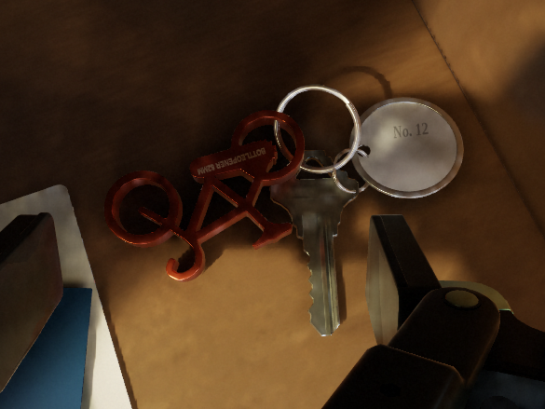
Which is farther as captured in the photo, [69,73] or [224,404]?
[69,73]

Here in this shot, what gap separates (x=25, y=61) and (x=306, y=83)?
0.083m

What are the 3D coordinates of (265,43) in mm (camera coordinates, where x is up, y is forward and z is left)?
(48, 181, 2)

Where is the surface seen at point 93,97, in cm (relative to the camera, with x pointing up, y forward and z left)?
(3.1, 17.6, 5.2)

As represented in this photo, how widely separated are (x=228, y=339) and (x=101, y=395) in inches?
1.38

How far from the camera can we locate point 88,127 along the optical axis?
6.86 inches

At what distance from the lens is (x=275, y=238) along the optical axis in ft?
0.519

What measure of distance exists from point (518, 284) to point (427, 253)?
0.083 feet

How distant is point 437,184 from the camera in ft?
0.537

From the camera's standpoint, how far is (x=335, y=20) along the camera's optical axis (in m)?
0.183

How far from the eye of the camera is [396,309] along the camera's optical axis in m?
0.104

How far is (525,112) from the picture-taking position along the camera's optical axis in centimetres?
15.2

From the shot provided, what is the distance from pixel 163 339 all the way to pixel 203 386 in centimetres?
1.6

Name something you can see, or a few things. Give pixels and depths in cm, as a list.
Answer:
- keys (426, 165): 16.6 cm

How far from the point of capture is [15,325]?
115 mm

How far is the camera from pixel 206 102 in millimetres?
176

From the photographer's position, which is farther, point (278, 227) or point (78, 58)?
point (78, 58)
